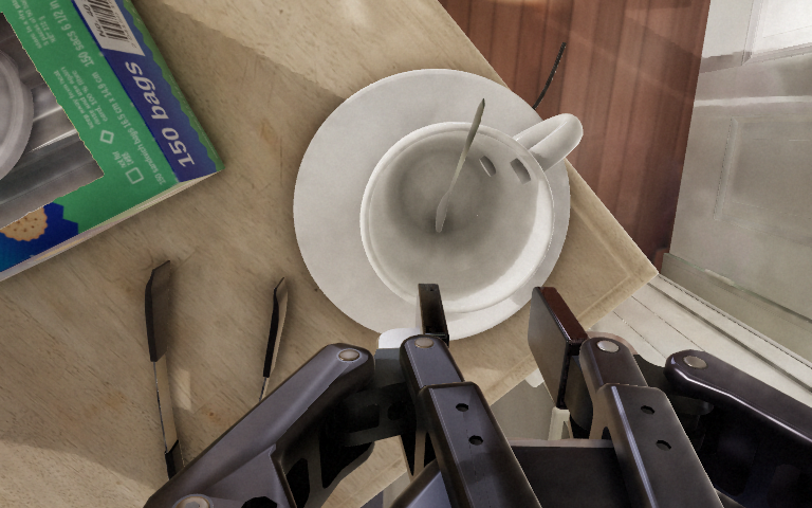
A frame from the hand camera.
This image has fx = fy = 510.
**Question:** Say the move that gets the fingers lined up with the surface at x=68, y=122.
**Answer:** 21.0 centimetres to the left, 4.7 centimetres up

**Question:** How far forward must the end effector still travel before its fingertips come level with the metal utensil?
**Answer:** 5.3 centimetres

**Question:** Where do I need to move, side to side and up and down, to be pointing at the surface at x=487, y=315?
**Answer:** 3.3 centimetres to the right, 8.8 centimetres down

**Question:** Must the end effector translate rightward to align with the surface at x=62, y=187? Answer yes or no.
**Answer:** No

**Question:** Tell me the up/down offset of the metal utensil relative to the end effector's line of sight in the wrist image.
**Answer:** 6.0 centimetres up

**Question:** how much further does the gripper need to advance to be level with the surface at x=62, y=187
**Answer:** 13.5 centimetres

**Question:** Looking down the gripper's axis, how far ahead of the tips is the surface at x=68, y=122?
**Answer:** 13.6 centimetres

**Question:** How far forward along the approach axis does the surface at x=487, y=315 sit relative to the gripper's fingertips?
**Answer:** 16.3 centimetres

